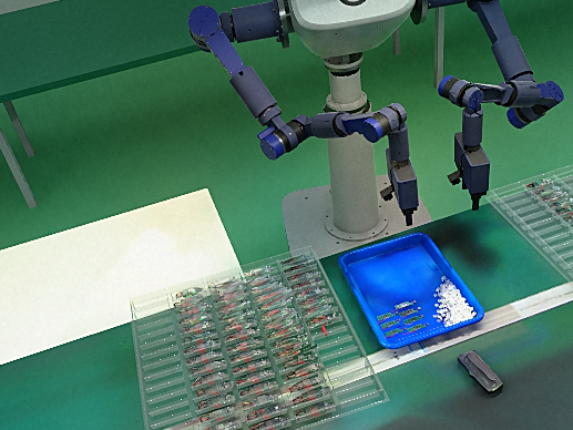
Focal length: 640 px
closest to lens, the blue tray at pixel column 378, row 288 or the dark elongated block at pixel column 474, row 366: the dark elongated block
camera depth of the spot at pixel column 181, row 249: 1.84 m
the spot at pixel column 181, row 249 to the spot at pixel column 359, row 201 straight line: 0.75 m
